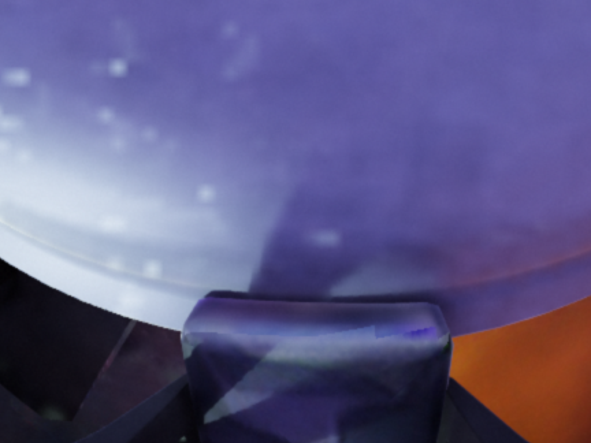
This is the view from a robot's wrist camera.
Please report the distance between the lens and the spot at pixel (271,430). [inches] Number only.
3.4
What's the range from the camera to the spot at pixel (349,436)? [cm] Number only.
8.4
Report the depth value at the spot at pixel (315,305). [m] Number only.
0.090
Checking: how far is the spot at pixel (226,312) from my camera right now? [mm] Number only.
88
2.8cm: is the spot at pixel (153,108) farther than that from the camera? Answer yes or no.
Yes.
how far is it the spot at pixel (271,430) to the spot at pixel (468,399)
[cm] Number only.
4.0
